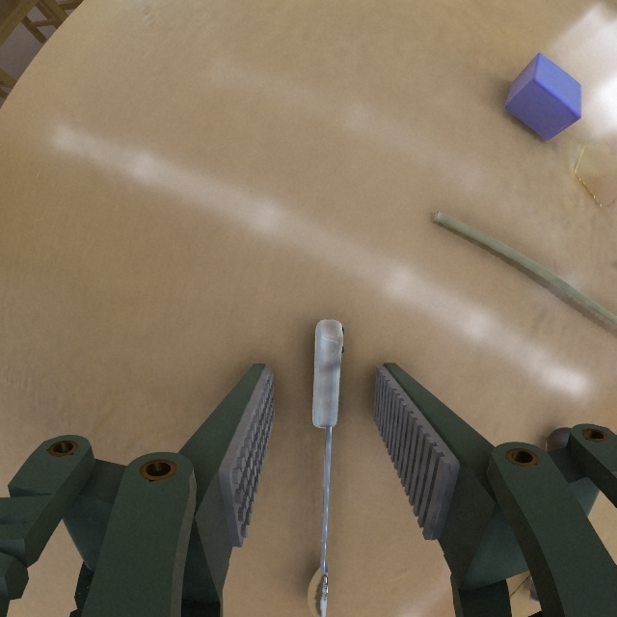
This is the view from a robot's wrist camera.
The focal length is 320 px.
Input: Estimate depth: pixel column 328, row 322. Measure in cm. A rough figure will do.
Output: 10 centimeters.
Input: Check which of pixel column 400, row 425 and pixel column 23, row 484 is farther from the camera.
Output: Pixel column 400, row 425.
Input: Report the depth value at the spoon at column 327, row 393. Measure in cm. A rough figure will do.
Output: 11 centimeters.
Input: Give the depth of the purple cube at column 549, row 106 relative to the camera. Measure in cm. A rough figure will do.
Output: 10 centimeters.
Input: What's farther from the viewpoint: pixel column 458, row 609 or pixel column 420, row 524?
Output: Pixel column 420, row 524.
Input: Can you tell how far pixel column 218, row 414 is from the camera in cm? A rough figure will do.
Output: 7 centimeters.
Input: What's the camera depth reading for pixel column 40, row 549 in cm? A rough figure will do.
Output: 2 centimeters.
